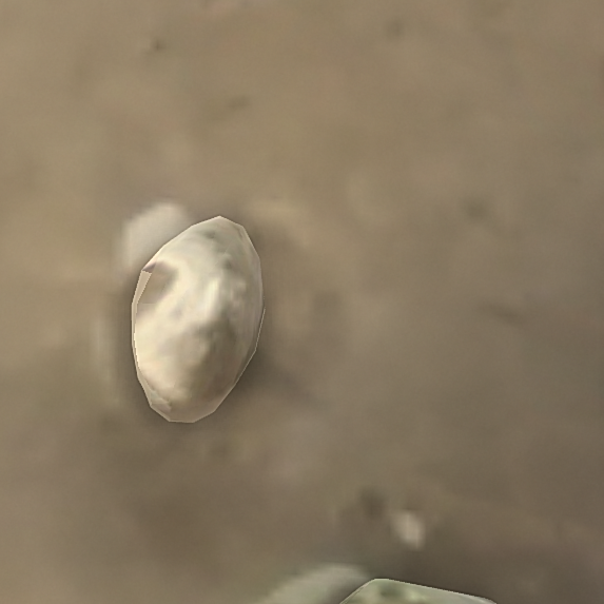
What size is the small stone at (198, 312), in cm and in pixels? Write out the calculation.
True size ≈ 6.6 cm
Edge pixels: (198, 223), (198, 420)
Apparent size = 420 − 223 = 197 px
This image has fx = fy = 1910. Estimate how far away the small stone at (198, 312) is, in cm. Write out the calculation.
Depth = focal length × true size ÷ apparent size = 1910 × 6.6 ÷ 197 = 64.0 cm
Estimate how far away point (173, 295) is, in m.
0.622
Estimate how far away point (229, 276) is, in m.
0.626
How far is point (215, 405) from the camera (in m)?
0.634
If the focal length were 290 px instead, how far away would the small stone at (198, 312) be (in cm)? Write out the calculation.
Depth = focal length × true size ÷ apparent size = 290 × 6.6 ÷ 197 = 9.7 cm
